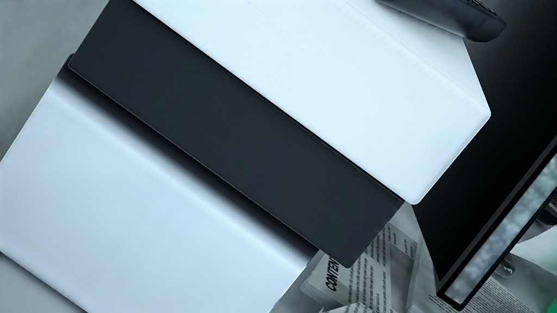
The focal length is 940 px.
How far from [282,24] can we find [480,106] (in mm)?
63

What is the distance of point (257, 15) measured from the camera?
27.8 centimetres

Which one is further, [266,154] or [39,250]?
[39,250]

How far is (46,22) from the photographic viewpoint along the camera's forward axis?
39.9 cm

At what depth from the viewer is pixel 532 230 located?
892 mm

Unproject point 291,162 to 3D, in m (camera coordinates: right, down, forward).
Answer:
(0.004, 0.002, 0.292)

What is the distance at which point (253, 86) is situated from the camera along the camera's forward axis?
285 millimetres

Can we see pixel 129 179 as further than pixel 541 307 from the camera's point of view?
No

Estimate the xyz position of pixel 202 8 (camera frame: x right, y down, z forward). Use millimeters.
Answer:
(-23, -44, 279)

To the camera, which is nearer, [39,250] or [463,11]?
[39,250]

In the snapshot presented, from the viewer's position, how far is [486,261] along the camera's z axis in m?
0.433

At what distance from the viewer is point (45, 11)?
1.261ft

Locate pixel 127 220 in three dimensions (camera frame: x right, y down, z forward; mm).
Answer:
(-51, 22, 317)

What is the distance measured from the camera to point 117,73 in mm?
291

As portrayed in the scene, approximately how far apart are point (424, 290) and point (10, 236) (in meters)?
0.242

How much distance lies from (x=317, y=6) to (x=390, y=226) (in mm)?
310

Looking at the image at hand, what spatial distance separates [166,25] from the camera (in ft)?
0.937

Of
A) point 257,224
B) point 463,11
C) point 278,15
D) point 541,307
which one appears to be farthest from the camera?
point 541,307

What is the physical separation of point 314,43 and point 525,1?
0.241 m

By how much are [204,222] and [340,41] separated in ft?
0.262

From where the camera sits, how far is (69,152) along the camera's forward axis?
0.313 metres

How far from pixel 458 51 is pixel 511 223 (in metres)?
0.109

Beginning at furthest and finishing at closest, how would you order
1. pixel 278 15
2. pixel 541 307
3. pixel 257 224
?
pixel 541 307 > pixel 257 224 > pixel 278 15
